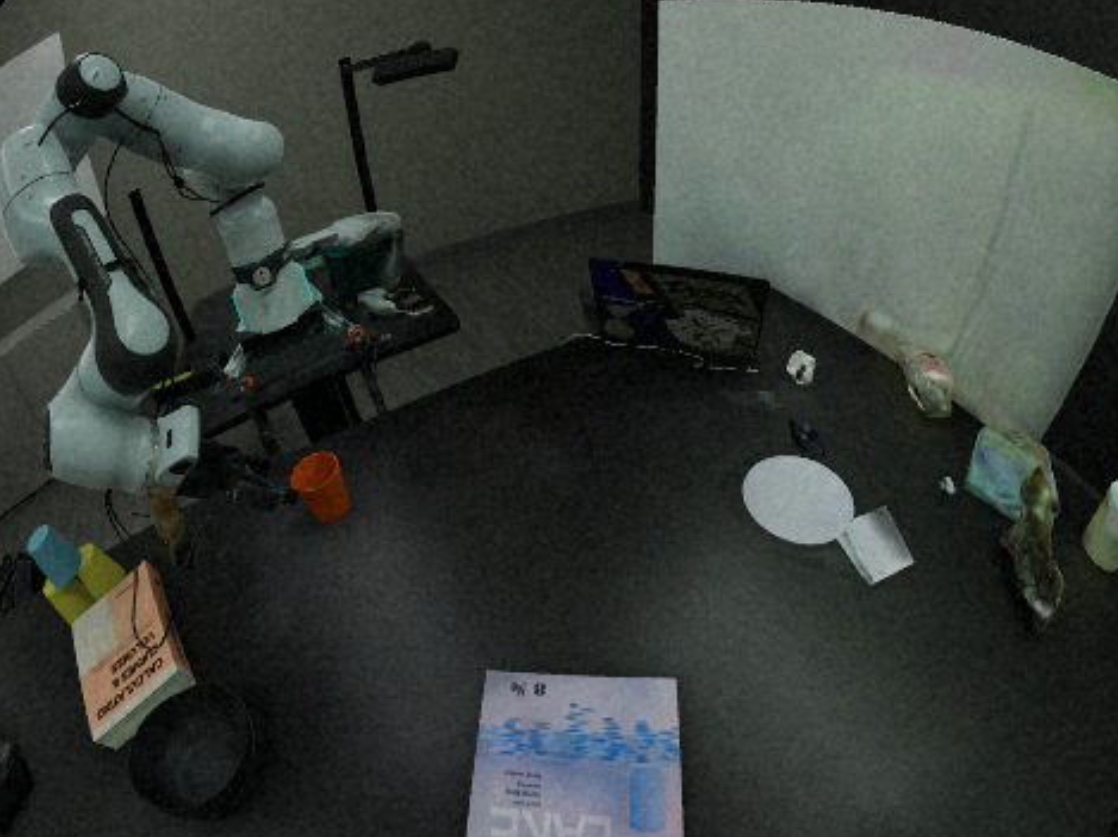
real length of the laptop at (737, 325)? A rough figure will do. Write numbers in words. thirty centimetres
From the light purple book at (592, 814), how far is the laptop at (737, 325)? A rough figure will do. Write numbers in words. eighty centimetres
